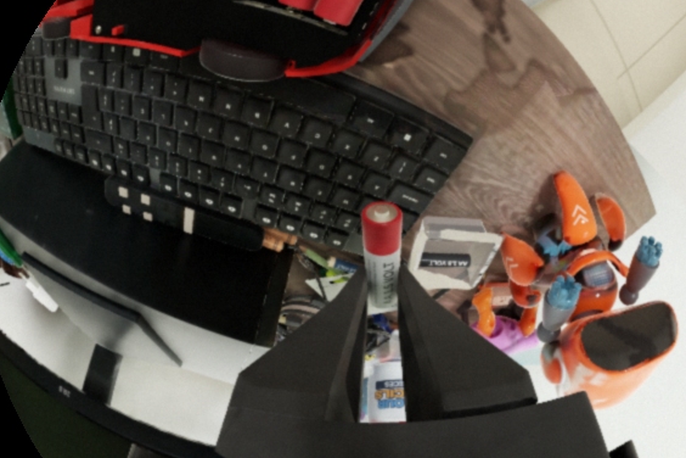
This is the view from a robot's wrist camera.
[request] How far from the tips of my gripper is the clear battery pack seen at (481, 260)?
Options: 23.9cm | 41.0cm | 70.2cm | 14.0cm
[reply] 14.0cm
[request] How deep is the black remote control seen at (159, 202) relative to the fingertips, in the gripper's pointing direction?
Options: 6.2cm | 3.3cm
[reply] 6.2cm
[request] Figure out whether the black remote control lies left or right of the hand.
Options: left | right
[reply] left
